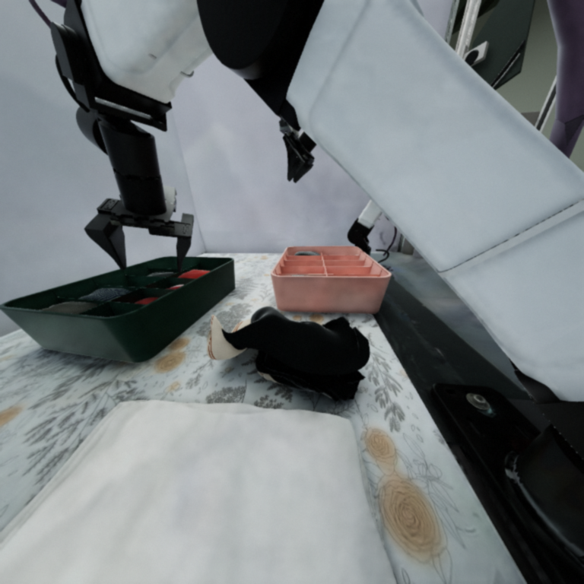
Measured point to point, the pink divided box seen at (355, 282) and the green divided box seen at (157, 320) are three hundred thirty-four millimetres apart.
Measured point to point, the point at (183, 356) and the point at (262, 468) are two hundred two millimetres apart.
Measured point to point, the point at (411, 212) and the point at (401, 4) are seventy-three millimetres apart.
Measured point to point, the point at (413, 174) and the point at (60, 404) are four hundred one millimetres apart.
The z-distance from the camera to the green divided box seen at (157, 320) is two hundred sixty-three millimetres.
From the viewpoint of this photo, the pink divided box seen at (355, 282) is three hundred thirty millimetres away.
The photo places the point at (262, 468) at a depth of one hundred thirty-eight millimetres.
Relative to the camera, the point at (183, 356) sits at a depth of two hundred seventy-three millimetres.
